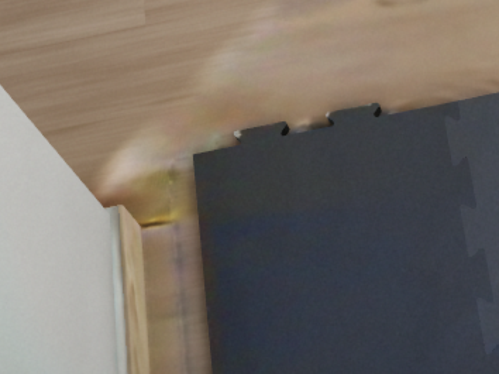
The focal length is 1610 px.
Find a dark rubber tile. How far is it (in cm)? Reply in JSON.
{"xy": [340, 208], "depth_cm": 193.8}
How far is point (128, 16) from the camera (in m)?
2.136
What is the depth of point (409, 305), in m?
1.866
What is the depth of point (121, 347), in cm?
182.6
